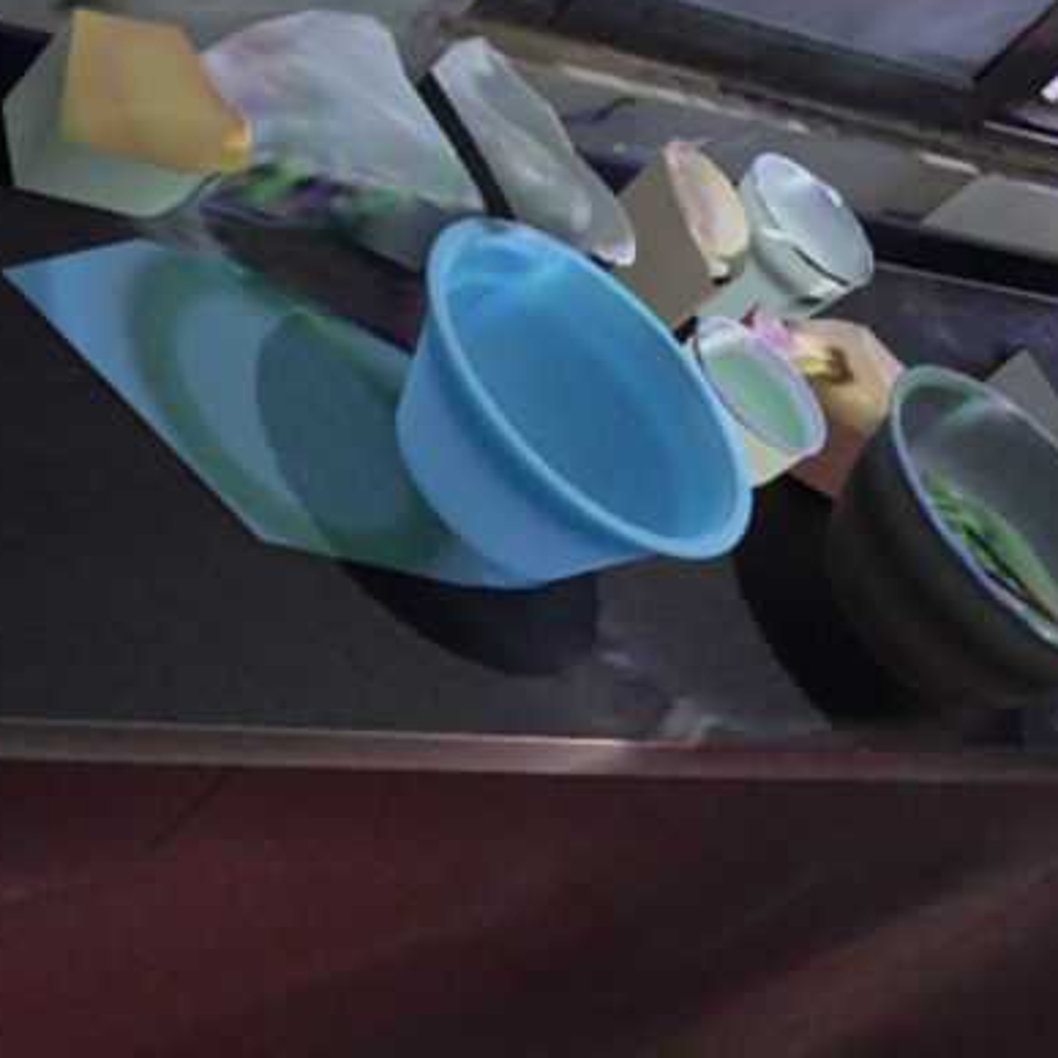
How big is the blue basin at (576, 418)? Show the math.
Actual span ≈ 25.0 cm
Opposite edges: (428, 297), (689, 558)
Span in pixels = sqrt((689 - 428)^2 + (558 - 297)^2) = 369 px
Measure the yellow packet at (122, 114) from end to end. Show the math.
Actual span ≈ 17.1 cm
Opposite edges: (11, 95), (250, 137)
Span in pixels = sqrt((250 - 11)^2 + (137 - 95)^2) = 243 px
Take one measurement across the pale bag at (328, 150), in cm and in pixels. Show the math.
Actual span ≈ 15.5 cm
Opposite edges: (237, 201), (419, 100)
Span in pixels = sqrt((419 - 237)^2 + (201 - 100)^2) = 208 px
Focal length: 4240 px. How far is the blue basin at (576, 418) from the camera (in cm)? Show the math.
Depth = focal length * actual span / span in pixels = 4240 * 25.0 / 369 = 287.3 cm
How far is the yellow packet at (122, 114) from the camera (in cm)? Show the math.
Depth = focal length * actual span / span in pixels = 4240 * 17.1 / 243 = 298.4 cm
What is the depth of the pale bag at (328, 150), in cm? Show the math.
Depth = focal length * actual span / span in pixels = 4240 * 15.5 / 208 = 316.0 cm
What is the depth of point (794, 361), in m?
3.267
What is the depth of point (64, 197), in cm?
286.2
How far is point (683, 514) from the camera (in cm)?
299.1
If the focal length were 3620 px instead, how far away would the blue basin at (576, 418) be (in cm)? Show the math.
Depth = focal length * actual span / span in pixels = 3620 * 25.0 / 369 = 245.3 cm
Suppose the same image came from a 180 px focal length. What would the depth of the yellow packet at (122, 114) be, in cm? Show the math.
Depth = focal length * actual span / span in pixels = 180 * 17.1 / 243 = 12.7 cm
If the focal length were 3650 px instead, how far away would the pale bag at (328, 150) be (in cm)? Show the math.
Depth = focal length * actual span / span in pixels = 3650 * 15.5 / 208 = 272.0 cm
